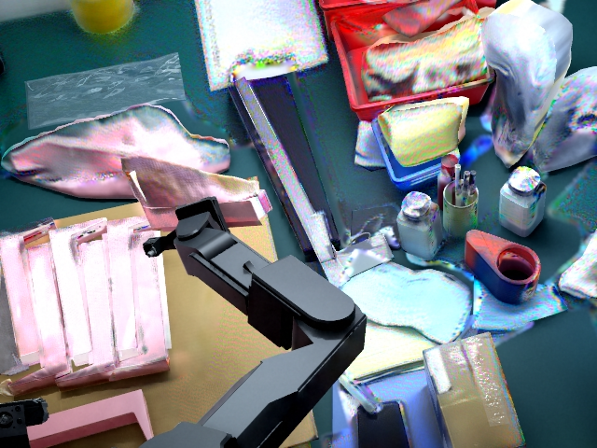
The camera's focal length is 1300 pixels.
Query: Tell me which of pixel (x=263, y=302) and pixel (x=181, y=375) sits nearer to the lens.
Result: pixel (x=263, y=302)
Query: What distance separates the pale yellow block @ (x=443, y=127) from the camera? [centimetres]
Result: 251
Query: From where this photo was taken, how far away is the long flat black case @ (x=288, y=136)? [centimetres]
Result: 261
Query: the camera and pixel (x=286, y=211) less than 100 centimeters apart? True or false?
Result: false
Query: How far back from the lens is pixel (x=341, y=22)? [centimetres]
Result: 271
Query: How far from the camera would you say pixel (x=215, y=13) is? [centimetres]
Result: 286
